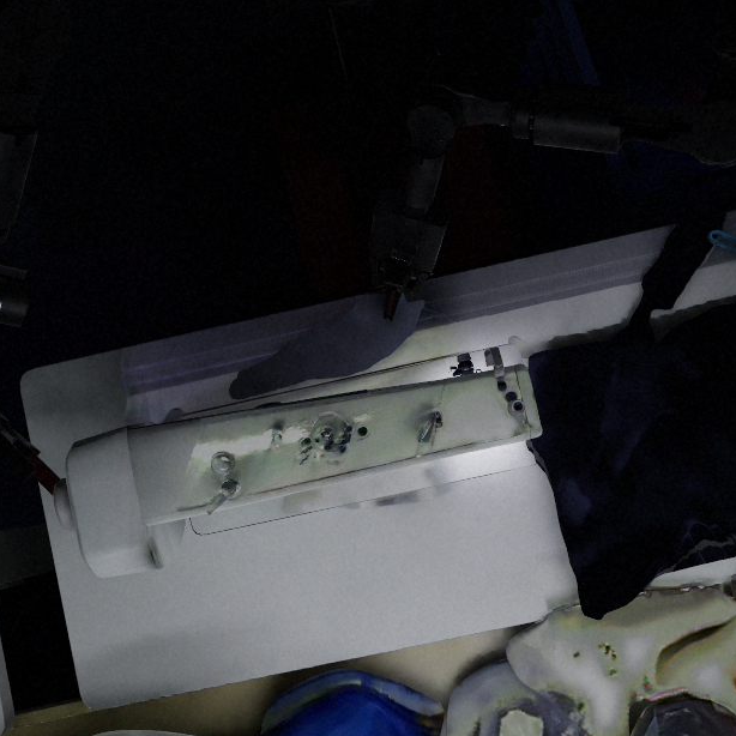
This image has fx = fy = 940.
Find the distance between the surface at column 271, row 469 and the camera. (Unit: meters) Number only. 1.17
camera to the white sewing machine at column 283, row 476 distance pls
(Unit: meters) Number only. 1.17
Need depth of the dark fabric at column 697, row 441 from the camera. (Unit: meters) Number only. 1.30
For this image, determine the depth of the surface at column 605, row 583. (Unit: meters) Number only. 1.32
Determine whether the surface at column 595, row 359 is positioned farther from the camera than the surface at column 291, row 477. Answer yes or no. Yes.
